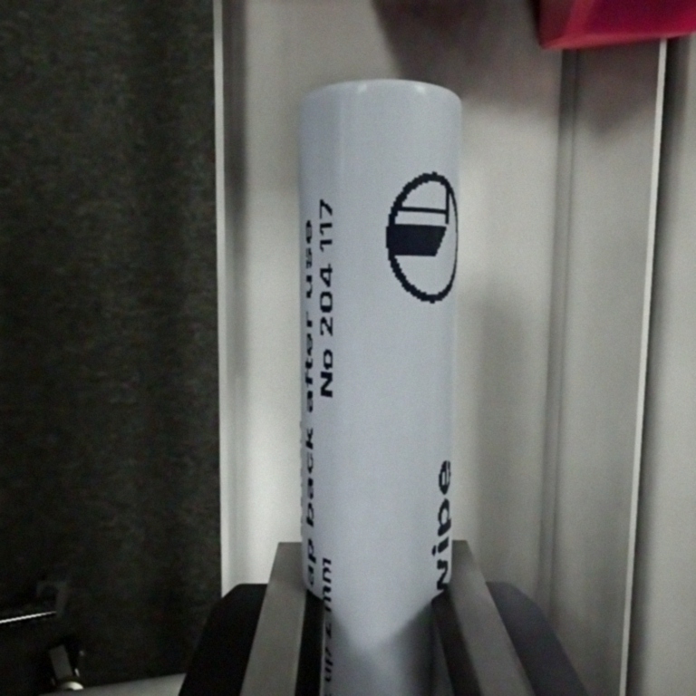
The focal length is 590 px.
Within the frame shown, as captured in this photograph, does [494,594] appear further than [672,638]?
No

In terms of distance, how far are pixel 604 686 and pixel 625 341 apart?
0.211 feet

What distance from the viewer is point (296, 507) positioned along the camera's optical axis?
0.369ft

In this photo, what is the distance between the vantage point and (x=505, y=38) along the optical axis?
113mm

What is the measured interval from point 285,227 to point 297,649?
0.071 meters

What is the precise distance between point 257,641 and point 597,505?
76 millimetres

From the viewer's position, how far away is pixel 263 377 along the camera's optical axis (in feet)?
0.356

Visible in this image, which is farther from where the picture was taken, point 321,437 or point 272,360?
point 272,360

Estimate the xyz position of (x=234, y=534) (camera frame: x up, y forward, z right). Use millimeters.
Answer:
(-34, 109, -21)

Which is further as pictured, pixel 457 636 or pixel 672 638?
pixel 672 638

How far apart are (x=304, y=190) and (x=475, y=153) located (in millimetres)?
60

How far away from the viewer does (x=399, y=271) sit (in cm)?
6.2

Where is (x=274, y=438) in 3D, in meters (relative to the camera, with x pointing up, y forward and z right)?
(-0.017, 0.110, -0.014)

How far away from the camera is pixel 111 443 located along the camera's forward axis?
2.413 ft

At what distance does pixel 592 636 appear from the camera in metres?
0.113

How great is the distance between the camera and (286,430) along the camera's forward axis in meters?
0.111

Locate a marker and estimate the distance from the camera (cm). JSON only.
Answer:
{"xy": [401, 217], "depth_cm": 6.1}

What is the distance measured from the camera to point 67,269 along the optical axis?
2.301 ft
